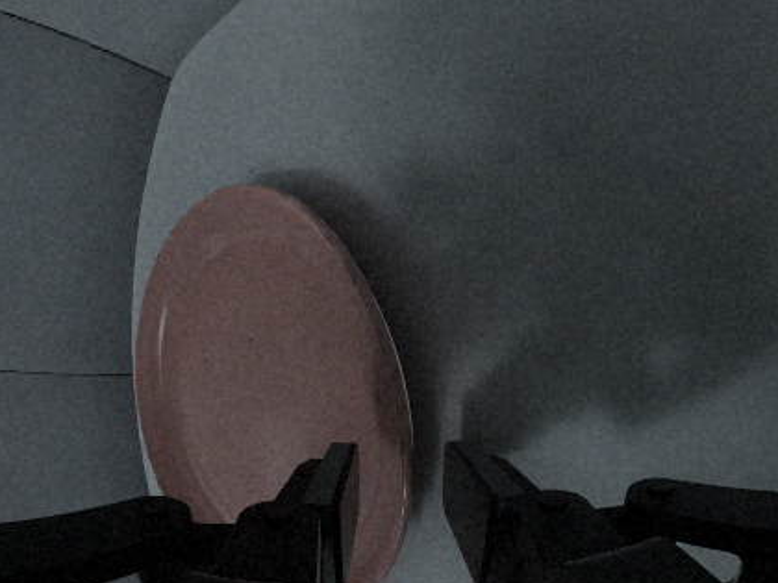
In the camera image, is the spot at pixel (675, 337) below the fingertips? No.
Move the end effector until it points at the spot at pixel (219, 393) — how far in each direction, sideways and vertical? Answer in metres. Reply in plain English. I'd say 0.089 metres to the left and 0.005 metres up.
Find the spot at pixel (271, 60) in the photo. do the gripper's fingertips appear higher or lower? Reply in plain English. The gripper's fingertips are lower in the photo.
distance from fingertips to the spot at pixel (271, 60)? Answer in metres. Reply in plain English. 0.235 metres from the fingertips.
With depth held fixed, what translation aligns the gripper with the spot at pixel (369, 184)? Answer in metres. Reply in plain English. Move the gripper 0.010 metres to the left and 0.094 metres up.
